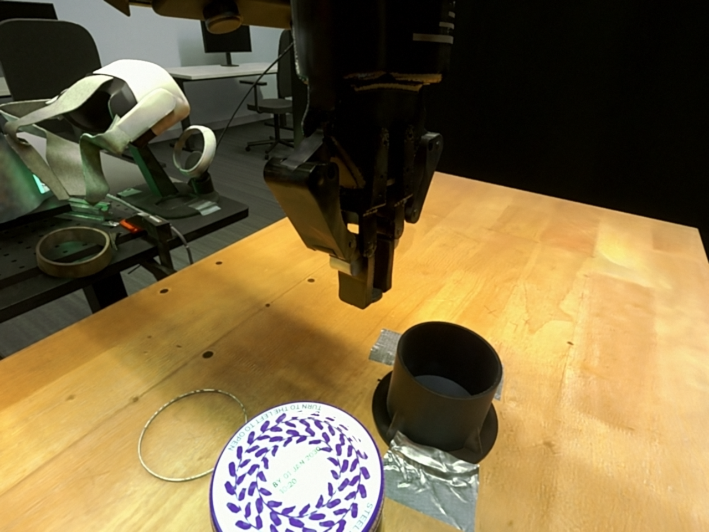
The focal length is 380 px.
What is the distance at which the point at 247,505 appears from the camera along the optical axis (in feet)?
0.44

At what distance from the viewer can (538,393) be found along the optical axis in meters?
0.35

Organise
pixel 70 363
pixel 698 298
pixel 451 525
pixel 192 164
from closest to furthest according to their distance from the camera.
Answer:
pixel 451 525, pixel 70 363, pixel 698 298, pixel 192 164

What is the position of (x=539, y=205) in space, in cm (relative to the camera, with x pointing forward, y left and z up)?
(73.1, -35.2, 11.5)

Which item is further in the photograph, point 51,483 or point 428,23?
point 51,483

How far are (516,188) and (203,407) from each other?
0.77 m

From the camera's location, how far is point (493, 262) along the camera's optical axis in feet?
1.78

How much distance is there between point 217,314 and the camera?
1.393ft

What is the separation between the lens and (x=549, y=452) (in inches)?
11.73

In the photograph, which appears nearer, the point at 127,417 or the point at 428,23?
the point at 428,23

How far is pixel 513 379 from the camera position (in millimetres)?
359

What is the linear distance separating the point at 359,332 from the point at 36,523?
280 mm

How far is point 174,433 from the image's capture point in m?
0.30

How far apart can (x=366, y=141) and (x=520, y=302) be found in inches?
13.94

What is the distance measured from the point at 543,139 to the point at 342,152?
74.6cm

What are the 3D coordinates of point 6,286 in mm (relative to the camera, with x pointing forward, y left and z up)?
(477, 432, -26)

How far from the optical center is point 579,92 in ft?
2.35
